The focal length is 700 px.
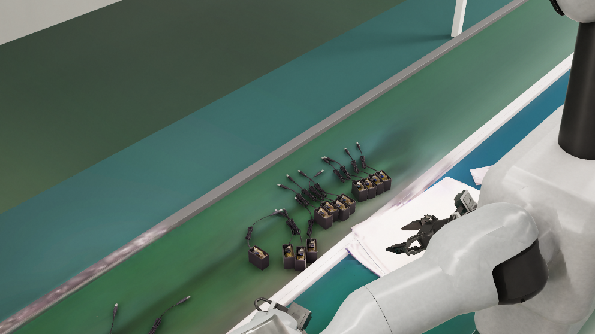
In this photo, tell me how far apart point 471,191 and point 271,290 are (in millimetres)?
670

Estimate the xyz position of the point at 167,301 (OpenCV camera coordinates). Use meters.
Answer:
(-0.308, 0.319, 1.655)

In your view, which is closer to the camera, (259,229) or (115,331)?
(115,331)

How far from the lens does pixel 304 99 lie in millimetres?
2393

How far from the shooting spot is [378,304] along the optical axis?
880mm

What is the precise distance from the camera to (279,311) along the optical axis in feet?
4.088

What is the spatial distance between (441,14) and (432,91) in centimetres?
64.4

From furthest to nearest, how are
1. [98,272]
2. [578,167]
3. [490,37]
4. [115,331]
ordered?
[490,37] → [98,272] → [115,331] → [578,167]

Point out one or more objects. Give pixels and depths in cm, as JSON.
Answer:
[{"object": "adapter", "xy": [321, 216], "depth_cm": 184.8}, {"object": "white rail", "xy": [522, 100], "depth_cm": 236.5}]

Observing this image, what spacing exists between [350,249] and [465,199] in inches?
14.56

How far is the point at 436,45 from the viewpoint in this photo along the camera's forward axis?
8.920 ft

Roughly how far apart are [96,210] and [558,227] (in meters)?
1.331

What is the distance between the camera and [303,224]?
188.0cm

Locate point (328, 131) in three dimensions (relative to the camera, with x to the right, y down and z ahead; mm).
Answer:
(99, -112, 2234)

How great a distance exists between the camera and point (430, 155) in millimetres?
2135

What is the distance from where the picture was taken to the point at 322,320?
1.614 meters

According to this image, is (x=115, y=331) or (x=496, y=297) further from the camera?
(x=115, y=331)

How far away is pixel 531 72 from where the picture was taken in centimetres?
255.8
